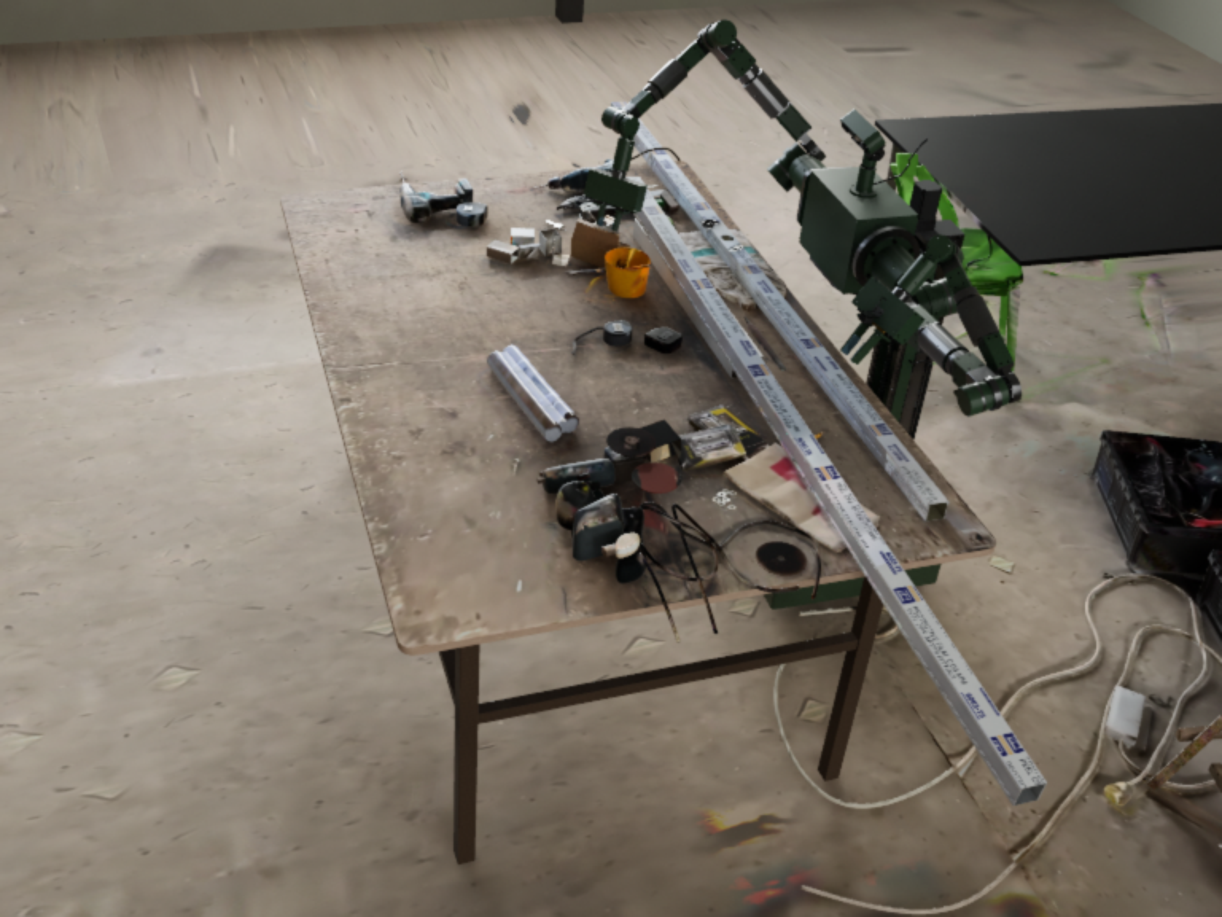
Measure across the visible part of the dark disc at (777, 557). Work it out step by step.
Real size: about 10.2 cm
Endpoints: (755, 552), (806, 565)
Apparent size = sqrt((806 - 755)^2 + (565 - 552)^2) = 53 px
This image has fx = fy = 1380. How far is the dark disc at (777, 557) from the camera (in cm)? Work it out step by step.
Depth = focal length * real size / apparent size = 1380 * 10.2 / 53 = 265.6 cm
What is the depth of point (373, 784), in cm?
326.9
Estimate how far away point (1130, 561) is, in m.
4.112
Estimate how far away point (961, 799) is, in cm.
336.1
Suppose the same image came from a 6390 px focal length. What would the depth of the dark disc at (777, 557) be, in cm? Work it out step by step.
Depth = focal length * real size / apparent size = 6390 * 10.2 / 53 = 1229.8 cm
